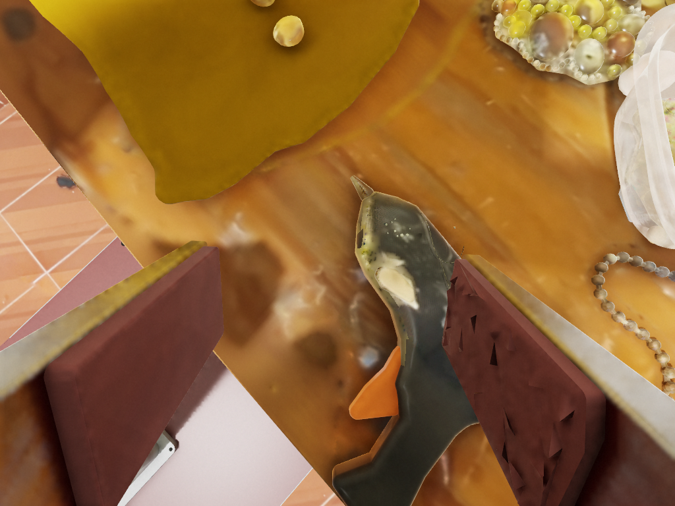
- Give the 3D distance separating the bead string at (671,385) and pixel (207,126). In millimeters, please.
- Around 251 mm.
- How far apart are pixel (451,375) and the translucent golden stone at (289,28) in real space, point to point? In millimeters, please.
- Around 185 mm.
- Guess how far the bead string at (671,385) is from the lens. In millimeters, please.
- Around 159 mm.
